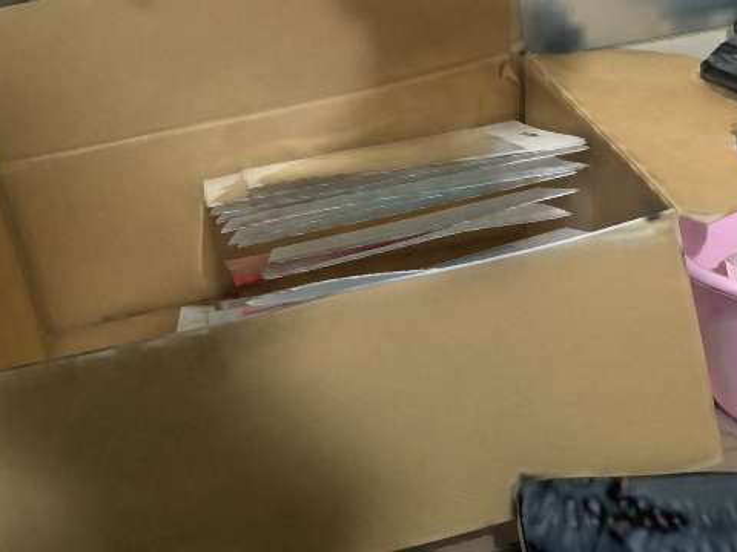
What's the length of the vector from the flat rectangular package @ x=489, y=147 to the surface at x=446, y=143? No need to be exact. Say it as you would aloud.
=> five centimetres
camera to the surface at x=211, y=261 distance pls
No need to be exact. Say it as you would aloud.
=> seventy-eight centimetres
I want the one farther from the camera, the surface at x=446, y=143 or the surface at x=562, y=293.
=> the surface at x=446, y=143
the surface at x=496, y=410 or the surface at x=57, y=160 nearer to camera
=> the surface at x=496, y=410
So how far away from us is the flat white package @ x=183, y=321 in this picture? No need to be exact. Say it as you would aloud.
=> seventy-three centimetres
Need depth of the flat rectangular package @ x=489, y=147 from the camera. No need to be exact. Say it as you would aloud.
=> sixty-six centimetres
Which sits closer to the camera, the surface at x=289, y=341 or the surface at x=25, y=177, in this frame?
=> the surface at x=289, y=341
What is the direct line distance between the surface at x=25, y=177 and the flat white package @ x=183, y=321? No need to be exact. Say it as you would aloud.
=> fifteen centimetres
